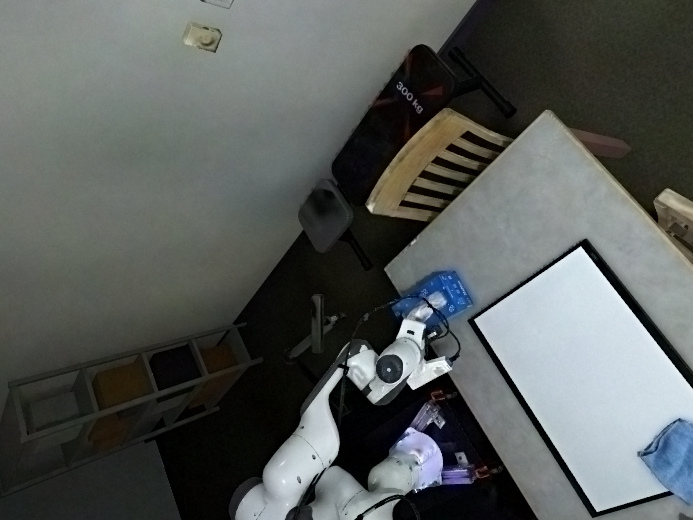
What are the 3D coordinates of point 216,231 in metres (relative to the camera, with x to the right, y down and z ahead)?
(-0.681, -0.159, 2.483)

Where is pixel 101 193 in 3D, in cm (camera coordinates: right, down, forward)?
(-95.3, -26.7, 184.7)

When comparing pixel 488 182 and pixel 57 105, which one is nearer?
pixel 488 182

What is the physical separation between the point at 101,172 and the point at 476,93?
1631mm

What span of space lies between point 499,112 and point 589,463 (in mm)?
1449

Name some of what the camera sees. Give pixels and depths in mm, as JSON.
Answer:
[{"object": "whiteboard", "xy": [595, 343], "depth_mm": 1159}]

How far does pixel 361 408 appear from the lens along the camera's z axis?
186.1 centimetres

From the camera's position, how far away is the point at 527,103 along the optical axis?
6.353 ft

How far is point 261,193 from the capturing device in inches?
93.95

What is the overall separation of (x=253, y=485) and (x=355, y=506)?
32.5 cm

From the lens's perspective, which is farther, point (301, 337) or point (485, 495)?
point (301, 337)

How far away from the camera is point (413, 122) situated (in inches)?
73.88

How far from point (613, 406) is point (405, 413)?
2.354ft

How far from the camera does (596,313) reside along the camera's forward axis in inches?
45.12

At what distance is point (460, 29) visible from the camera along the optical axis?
2.012 meters

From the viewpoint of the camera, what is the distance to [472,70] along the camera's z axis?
2.043 meters

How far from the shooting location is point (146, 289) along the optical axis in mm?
2635

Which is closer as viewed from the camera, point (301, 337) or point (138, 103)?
point (138, 103)
